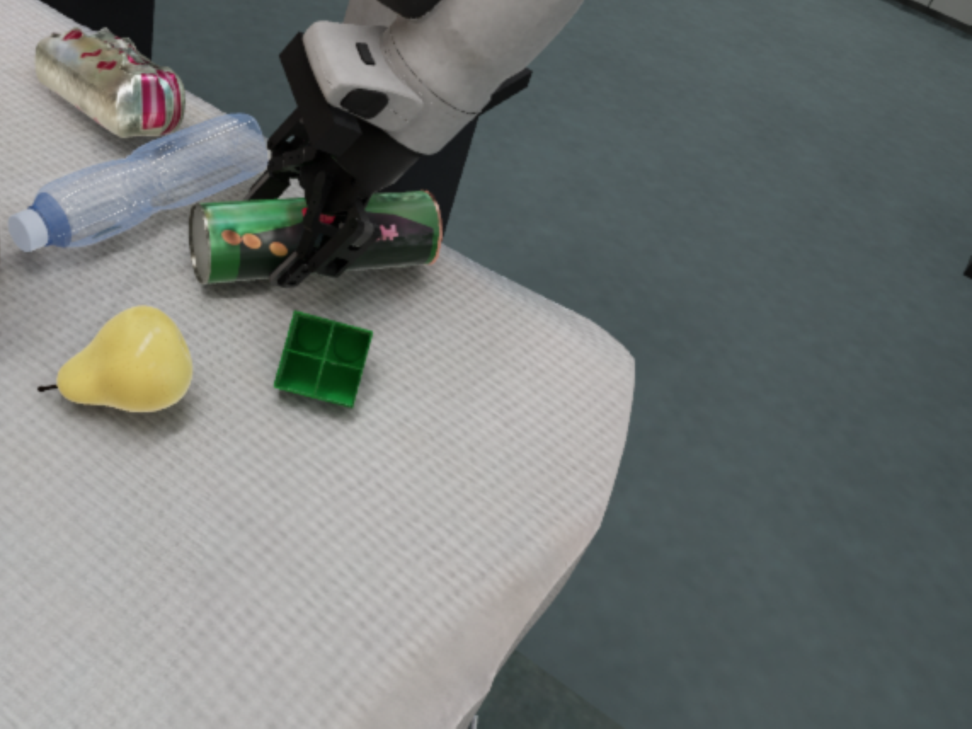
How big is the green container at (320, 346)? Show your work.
Actual size ≈ 5.9 cm
Opposite edges: (312, 398), (333, 320)
Size in the image = √((333 - 312)² + (398 - 320)²) = 81 px
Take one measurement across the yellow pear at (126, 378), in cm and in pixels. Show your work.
Actual size ≈ 6.3 cm
Opposite edges: (92, 341), (156, 410)
Size in the image = √((156 - 92)² + (410 - 341)²) = 94 px
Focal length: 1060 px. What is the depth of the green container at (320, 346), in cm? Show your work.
Depth = focal length × actual size / size in the image = 1060 × 5.9 / 81 = 77.2 cm
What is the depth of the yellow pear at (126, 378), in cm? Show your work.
Depth = focal length × actual size / size in the image = 1060 × 6.3 / 94 = 71.0 cm
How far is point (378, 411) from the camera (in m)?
0.794
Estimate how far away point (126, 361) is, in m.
0.693
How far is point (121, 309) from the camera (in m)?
0.813
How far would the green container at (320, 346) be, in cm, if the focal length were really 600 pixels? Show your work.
Depth = focal length × actual size / size in the image = 600 × 5.9 / 81 = 43.7 cm
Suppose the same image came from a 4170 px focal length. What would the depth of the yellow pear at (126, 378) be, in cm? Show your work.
Depth = focal length × actual size / size in the image = 4170 × 6.3 / 94 = 279.5 cm
